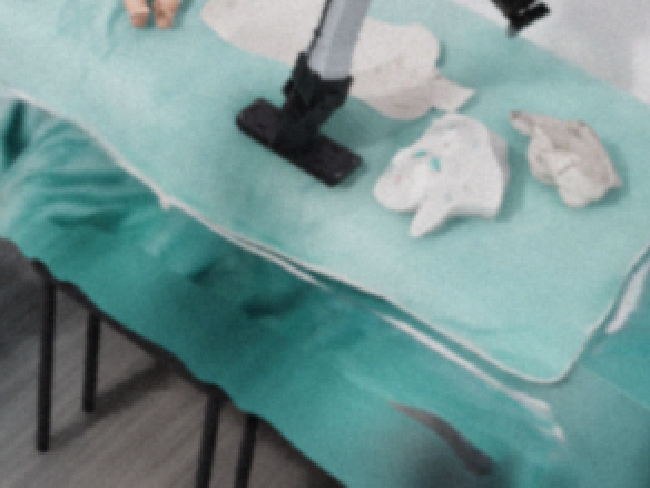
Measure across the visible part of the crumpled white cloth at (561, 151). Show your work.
Actual span ≈ 11.6 cm
Endpoints: (529, 168), (596, 134)
Apparent span = √((596 - 529)² + (168 - 134)²) = 75 px
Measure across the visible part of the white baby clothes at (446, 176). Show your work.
Actual span ≈ 15.9 cm
Endpoints: (414, 144), (490, 220)
Apparent span = √((490 - 414)² + (220 - 144)²) = 107 px
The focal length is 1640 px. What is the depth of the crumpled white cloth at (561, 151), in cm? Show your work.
Depth = focal length · actual span / apparent span = 1640 · 11.6 / 75 = 253.7 cm
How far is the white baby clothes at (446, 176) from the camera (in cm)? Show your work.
Depth = focal length · actual span / apparent span = 1640 · 15.9 / 107 = 243.7 cm
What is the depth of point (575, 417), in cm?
225.4
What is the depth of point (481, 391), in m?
2.33
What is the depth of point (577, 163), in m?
2.44
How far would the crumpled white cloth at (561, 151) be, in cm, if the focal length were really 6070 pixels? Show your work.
Depth = focal length · actual span / apparent span = 6070 · 11.6 / 75 = 938.8 cm
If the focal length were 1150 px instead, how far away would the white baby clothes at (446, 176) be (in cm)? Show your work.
Depth = focal length · actual span / apparent span = 1150 · 15.9 / 107 = 170.9 cm
